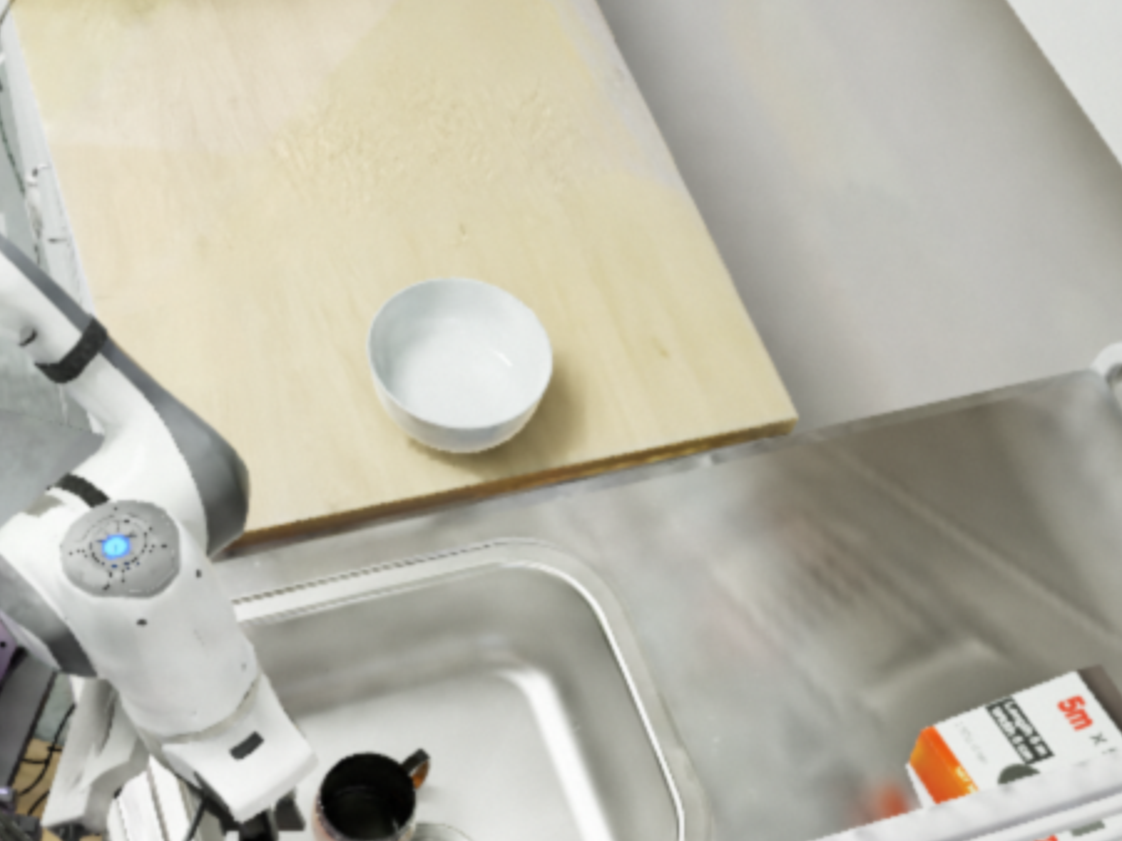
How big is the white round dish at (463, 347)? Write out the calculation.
Actual span ≈ 17.3 cm
Edges: (371, 365), (551, 365)
Span in the image = 551 - 371 = 180 px
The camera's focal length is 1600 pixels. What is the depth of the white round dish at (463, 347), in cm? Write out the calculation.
Distance = focal length × actual span / span in the image = 1600 × 17.3 / 180 = 153.8 cm
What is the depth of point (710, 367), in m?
1.643
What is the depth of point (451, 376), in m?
1.570
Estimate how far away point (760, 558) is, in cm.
155.0
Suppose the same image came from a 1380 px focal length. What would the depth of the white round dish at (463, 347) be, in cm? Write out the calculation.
Distance = focal length × actual span / span in the image = 1380 × 17.3 / 180 = 132.6 cm
